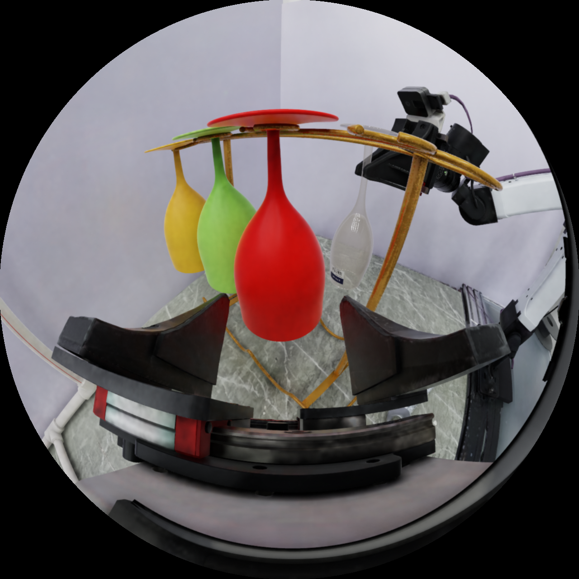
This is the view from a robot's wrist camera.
camera-to-red wine glass at (278, 254) distance	12.5 cm
nearest to cam (the clear wine glass at (348, 274)|the gold wine glass rack at (429, 149))	the gold wine glass rack
measured depth of the yellow wine glass at (189, 261)	23.5 cm
the point at (158, 169) vs the point at (346, 166) farther	the point at (346, 166)
point-to-point distance the yellow wine glass at (189, 261)–the red wine glass at (278, 254)	16.5 cm
the point at (198, 198) vs the point at (321, 157) closest	the point at (198, 198)
the point at (170, 348) depth (from camera)	7.1 cm
